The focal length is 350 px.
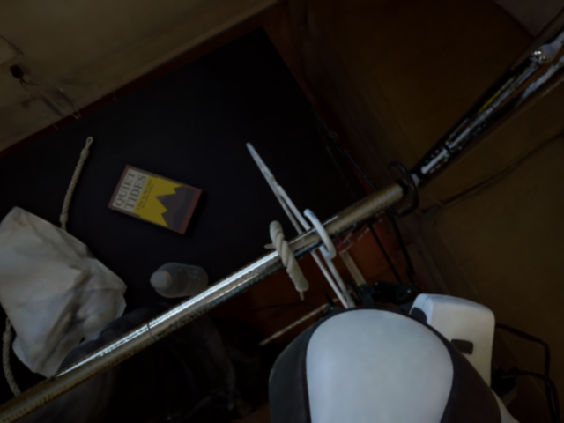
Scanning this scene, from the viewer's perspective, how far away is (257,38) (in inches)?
34.16

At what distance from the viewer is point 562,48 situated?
0.148 m

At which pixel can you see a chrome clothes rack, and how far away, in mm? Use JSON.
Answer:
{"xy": [539, 74], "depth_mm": 164}

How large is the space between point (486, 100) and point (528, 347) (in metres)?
0.724

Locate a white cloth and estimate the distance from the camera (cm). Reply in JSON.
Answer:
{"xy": [63, 269], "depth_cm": 73.1}

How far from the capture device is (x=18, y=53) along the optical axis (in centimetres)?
104.4

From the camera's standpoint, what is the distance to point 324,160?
79.4 cm

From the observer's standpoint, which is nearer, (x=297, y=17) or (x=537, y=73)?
(x=537, y=73)

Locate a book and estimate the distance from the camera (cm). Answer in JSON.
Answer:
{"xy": [165, 194], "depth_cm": 77.8}

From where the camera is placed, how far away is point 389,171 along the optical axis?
86.7cm

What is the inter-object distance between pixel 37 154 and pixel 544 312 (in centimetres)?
118.3

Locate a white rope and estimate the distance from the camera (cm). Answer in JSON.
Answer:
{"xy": [285, 256], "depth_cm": 32.4}

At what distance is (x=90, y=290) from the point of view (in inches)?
28.40

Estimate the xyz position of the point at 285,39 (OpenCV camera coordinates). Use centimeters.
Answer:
(1.4, -68.6, 137.9)

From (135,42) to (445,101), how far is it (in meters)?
1.054

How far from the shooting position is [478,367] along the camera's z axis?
259mm

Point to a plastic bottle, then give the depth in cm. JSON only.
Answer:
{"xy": [196, 278], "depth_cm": 66.4}

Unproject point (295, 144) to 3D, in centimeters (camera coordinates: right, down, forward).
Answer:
(3.3, -15.5, 80.5)

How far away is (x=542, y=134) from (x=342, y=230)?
720 mm

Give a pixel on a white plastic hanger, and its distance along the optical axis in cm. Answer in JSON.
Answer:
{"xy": [311, 215], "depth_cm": 34.3}

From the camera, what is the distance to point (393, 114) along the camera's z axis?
0.795m

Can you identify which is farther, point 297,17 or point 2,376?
point 297,17

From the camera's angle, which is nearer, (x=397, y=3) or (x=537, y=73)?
(x=537, y=73)
